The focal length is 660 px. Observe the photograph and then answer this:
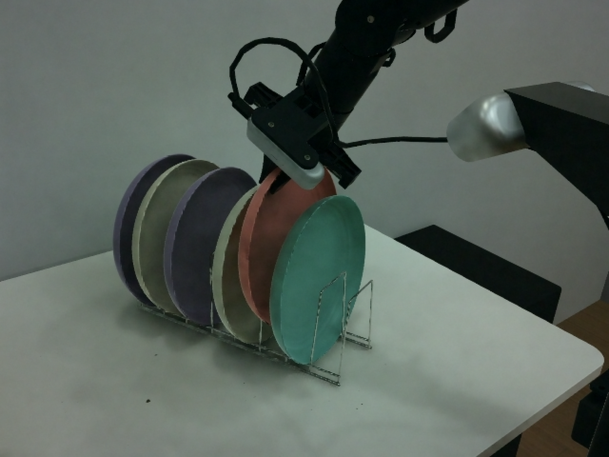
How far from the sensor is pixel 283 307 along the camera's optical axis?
0.74m

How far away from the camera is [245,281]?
690mm

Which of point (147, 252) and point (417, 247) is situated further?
point (417, 247)

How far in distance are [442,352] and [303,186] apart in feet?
1.11

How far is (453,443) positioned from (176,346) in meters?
0.34

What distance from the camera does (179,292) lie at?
798 mm

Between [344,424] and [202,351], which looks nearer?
[344,424]

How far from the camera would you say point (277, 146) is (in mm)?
602

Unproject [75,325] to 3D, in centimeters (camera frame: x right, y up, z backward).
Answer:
(-28.8, -12.1, -83.1)

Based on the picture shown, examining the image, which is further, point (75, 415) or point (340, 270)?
point (340, 270)

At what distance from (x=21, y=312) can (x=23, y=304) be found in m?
0.02

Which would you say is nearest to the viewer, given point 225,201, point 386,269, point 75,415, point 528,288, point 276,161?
point 276,161

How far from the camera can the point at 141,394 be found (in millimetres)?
724

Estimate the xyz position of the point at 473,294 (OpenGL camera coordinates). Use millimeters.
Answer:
(245, -96, -958)

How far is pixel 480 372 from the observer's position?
0.80 metres

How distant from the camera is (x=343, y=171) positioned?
2.204ft

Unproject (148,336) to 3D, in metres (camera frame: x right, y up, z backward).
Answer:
(-0.193, -0.134, -0.819)

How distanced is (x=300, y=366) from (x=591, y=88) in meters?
0.56

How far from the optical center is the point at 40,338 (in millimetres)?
802

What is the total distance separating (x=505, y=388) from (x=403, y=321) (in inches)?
6.48

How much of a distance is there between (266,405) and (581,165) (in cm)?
55.5

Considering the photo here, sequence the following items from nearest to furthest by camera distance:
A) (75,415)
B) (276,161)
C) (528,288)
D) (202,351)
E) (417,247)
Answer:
(276,161) < (75,415) < (202,351) < (528,288) < (417,247)

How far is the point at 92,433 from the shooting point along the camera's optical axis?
2.191 ft
